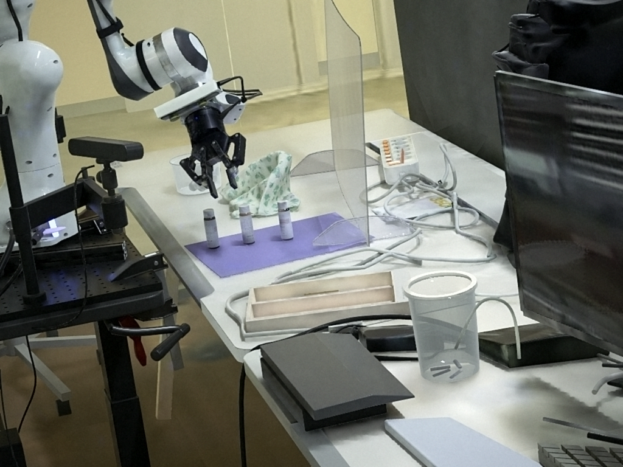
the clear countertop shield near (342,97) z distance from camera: 3.5 m
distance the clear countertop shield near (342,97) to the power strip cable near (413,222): 0.3 m
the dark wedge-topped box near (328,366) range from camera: 2.5 m
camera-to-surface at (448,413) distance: 2.4 m
